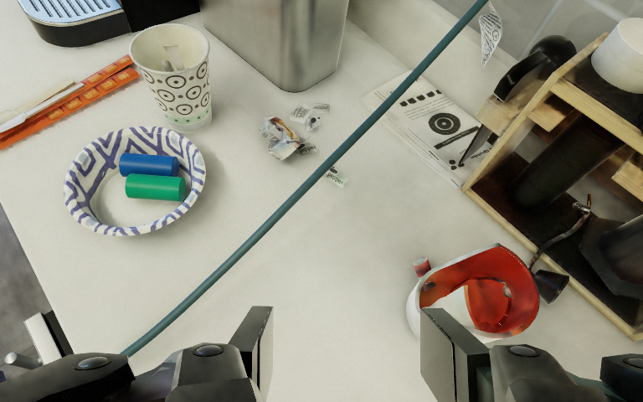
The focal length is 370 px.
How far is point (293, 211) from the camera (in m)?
0.464
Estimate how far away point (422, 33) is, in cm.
57.6
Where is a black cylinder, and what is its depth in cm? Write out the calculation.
Position in the image: (577, 139)
Edge pixels: (544, 148), (577, 181)
Size in the image = √((577 − 544)² + (181 − 148)²) = 47 px
True size ≈ 5.2 cm
Depth = focal length × true size / size in the image = 370 × 5.2 / 47 = 40.9 cm
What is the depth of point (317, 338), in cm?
38.9
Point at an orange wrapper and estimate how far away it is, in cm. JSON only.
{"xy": [14, 137], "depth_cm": 47.0}
